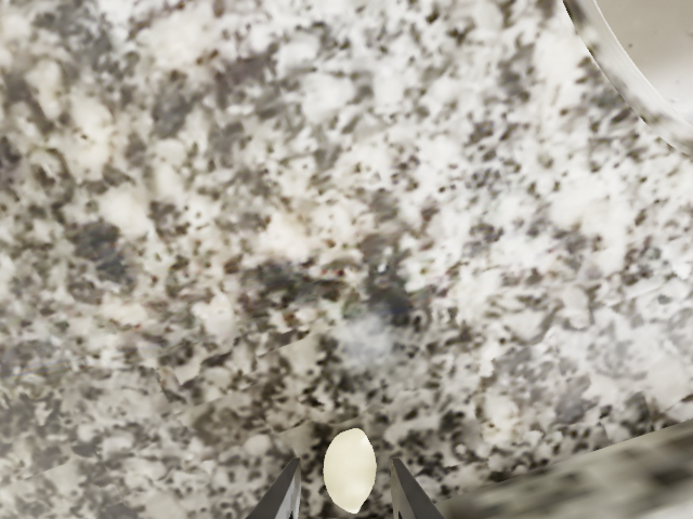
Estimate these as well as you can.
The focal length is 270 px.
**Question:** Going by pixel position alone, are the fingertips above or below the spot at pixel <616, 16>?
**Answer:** Below.

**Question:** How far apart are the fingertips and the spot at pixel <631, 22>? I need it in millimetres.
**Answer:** About 343 millimetres.

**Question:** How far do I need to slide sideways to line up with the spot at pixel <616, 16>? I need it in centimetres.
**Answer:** 19.8 centimetres to the right.

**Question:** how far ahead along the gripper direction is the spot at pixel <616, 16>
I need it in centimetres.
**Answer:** About 12.7 centimetres.

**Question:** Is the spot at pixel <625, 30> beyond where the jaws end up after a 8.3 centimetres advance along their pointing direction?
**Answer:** Yes.

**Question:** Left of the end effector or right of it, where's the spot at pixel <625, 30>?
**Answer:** Right.

